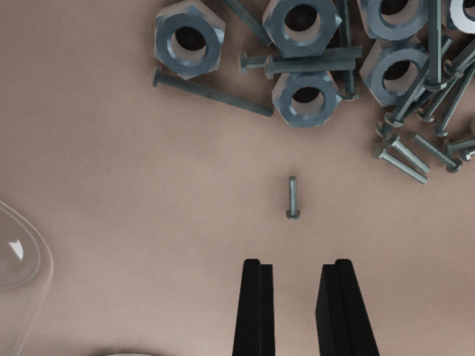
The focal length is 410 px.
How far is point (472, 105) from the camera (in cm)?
13.2
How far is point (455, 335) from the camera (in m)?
0.226
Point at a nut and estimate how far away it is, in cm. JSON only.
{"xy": [374, 21], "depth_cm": 10.4}
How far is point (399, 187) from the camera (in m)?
0.154
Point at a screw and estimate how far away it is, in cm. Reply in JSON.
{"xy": [318, 66], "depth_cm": 11.3}
